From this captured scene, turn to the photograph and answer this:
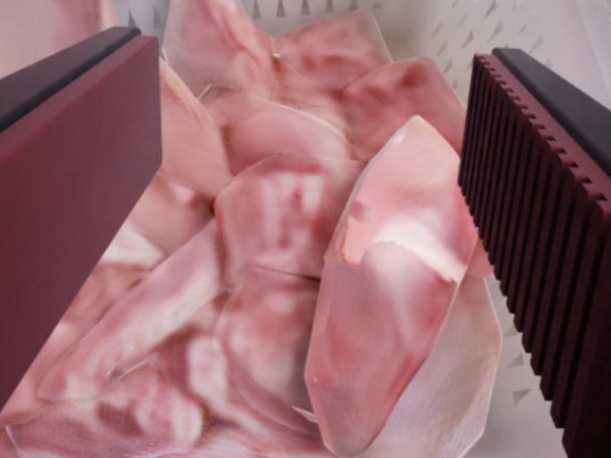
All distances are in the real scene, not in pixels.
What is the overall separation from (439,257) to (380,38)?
0.127 metres

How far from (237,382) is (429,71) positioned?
0.424 feet

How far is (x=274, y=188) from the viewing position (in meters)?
0.233

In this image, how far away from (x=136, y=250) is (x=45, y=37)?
2.95 inches

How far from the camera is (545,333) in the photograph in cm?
7.4

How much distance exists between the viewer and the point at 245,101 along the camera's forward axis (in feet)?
0.911

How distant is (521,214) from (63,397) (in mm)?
177

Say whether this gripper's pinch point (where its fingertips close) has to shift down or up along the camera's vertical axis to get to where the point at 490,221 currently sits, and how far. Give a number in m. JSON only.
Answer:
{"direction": "down", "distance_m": 0.018}

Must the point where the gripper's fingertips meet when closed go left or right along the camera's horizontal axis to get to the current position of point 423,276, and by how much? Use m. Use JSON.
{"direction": "right", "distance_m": 0.032}

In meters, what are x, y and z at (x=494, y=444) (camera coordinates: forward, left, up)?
(0.248, -0.062, -0.070)

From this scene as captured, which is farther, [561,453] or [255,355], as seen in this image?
[255,355]

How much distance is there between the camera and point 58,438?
0.228 metres

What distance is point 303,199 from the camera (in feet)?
0.770

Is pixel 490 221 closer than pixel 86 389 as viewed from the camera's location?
Yes

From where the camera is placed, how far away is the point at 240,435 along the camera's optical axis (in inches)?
9.38

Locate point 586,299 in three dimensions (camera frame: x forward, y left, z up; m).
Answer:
(0.063, -0.023, -0.006)

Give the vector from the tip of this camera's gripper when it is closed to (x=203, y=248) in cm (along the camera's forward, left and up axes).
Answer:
(12.2, 3.4, -2.6)

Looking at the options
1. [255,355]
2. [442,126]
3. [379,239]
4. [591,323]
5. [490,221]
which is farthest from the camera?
[442,126]

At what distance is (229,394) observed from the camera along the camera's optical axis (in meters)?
0.237

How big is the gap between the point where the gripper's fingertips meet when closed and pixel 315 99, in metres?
0.173

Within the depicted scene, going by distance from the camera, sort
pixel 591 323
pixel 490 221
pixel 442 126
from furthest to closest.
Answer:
1. pixel 442 126
2. pixel 490 221
3. pixel 591 323

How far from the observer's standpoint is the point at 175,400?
9.08 inches

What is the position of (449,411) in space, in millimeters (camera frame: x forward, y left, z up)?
(221, -41, -53)

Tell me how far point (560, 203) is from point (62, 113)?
0.164 feet

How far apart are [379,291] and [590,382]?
146 mm

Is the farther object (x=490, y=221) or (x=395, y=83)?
(x=395, y=83)

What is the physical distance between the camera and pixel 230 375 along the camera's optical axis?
0.235 meters
